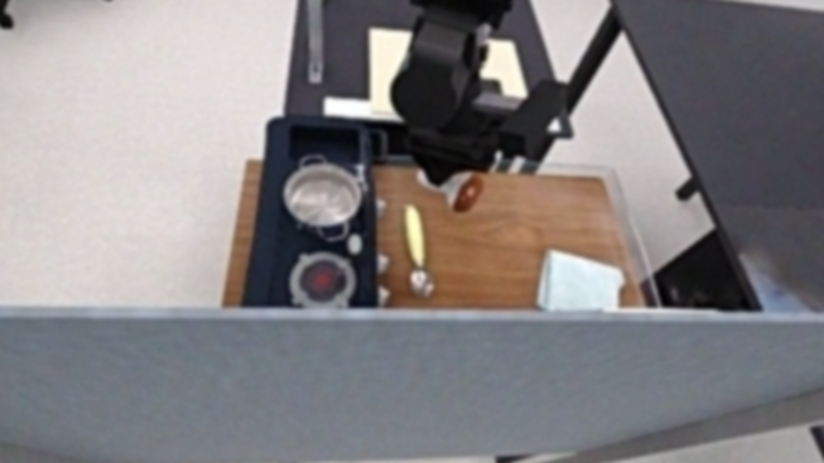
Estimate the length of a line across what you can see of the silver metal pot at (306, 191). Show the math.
True size ≈ 9.6 cm
Edges: (287, 183), (353, 212)
Apparent size = √((353 − 287)² + (212 − 183)²) = 72 px
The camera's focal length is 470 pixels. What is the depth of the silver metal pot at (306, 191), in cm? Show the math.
Distance from the camera = focal length × true size / apparent size = 470 × 9.6 / 72 = 62.7 cm
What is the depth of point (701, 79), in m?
0.92
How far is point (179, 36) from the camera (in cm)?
183.8
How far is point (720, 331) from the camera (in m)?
0.21
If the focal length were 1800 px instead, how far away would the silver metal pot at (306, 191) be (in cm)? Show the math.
Distance from the camera = focal length × true size / apparent size = 1800 × 9.6 / 72 = 240.0 cm
